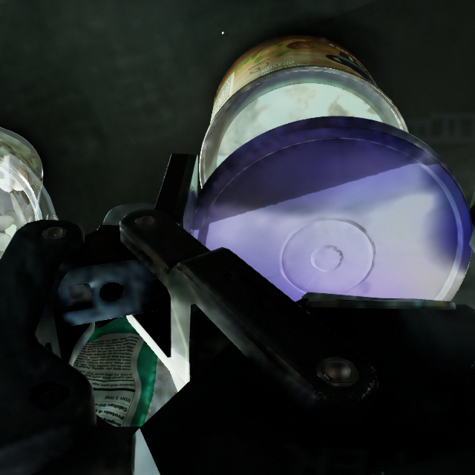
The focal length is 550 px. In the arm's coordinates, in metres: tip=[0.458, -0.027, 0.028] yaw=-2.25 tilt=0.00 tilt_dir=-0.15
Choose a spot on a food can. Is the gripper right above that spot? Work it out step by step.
Food can: pixel (324, 56)
Where the gripper would land: (315, 124)
Offset right in the picture ≈ 0.004 m
Offset up in the picture ≈ 0.021 m
Picture right, in the arm's axes = (cos(yaw), sin(yaw)) = (cos(-2.25), sin(-2.25)) = (-0.628, -0.778)
Picture up, in the arm's axes = (-sin(yaw), cos(yaw)) = (0.778, -0.628)
Move = offset right * picture right + offset up * picture up = 0.004 * (-0.628, -0.778) + 0.021 * (0.778, -0.628) = (0.014, -0.016) m
Target = tip + move = (0.458, -0.027) + (0.014, -0.016) = (0.472, -0.043) m
Length of the move = sqrt(0.014^2 + (-0.016)^2) = 0.021 m
Lined up (within 0.02 m)? 0.021 >= 0.02, so no
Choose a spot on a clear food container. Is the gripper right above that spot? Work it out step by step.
Clear food container: pixel (12, 165)
Where the gripper would land: (315, 124)
Offset right in the picture ≈ -0.120 m
Offset up in the picture ≈ -0.023 m
Picture right, in the arm's axes = (cos(yaw), sin(yaw)) = (cos(-2.25), sin(-2.25)) = (-0.628, -0.778)
Picture up, in the arm's axes = (-sin(yaw), cos(yaw)) = (0.778, -0.628)
Move = offset right * picture right + offset up * picture up = -0.120 * (-0.628, -0.778) + (-0.023) * (0.778, -0.628) = (0.057, 0.108) m
Target = tip + move = (0.458, -0.027) + (0.057, 0.108) = (0.515, 0.081) m
Length of the move = sqrt(0.057^2 + 0.108^2) = 0.122 m
Lined up (within 0.02 m)? 0.122 >= 0.02, so no
